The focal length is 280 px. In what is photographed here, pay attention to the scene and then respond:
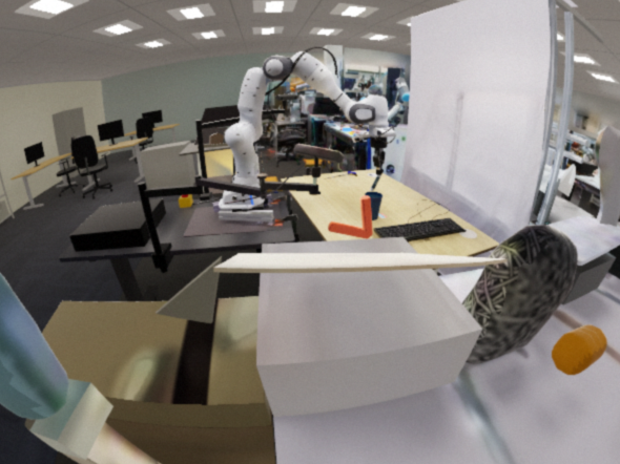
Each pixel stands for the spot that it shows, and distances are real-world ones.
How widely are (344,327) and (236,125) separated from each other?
971 millimetres

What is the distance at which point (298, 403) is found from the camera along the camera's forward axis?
37.5 cm

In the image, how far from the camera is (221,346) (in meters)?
0.470

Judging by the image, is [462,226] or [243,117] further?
[462,226]

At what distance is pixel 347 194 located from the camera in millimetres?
1631

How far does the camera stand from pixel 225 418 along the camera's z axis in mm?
389

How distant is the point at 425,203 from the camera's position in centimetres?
151.6

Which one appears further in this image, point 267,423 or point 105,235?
point 105,235

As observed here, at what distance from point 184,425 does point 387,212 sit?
1277mm

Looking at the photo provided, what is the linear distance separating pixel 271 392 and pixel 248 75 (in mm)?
1114

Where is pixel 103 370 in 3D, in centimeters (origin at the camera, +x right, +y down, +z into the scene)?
(-39.0, 26.3, 38.1)

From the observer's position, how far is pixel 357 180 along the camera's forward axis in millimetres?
1877

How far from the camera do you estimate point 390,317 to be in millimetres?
388

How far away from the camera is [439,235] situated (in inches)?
45.84

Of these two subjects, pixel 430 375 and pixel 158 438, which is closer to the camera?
pixel 430 375

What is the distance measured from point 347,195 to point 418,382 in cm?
130.2

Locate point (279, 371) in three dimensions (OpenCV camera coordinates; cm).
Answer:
(-3.9, 17.7, 32.3)
